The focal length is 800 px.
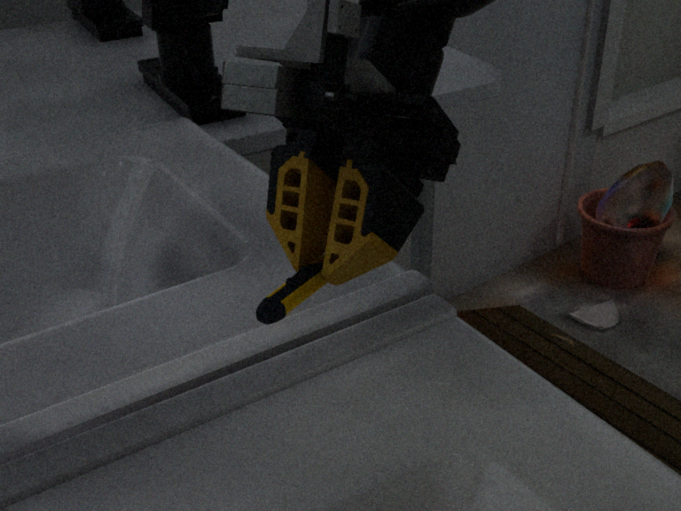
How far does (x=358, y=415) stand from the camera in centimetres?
42.4

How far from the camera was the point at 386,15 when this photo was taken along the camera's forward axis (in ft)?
1.467

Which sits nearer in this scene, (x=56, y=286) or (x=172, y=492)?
(x=172, y=492)

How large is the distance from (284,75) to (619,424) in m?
1.593

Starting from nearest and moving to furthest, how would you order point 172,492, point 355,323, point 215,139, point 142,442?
1. point 172,492
2. point 142,442
3. point 355,323
4. point 215,139

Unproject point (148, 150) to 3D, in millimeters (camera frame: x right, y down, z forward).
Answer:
(-177, -97, 741)

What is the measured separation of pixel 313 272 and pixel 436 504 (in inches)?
5.25

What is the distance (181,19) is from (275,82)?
57.2 centimetres

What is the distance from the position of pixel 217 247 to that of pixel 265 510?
0.282 m

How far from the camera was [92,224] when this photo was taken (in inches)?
28.82

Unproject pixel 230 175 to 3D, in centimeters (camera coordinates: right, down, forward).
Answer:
(-9.4, -6.9, 68.9)

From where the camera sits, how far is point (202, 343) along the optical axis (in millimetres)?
481

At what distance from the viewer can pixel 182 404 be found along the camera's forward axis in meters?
0.427

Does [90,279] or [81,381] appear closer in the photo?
[81,381]

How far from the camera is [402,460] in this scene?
39.5 cm

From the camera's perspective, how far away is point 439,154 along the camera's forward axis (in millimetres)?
428

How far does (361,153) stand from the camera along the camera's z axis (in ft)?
1.349

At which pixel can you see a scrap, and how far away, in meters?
[600,326], 2.280 meters
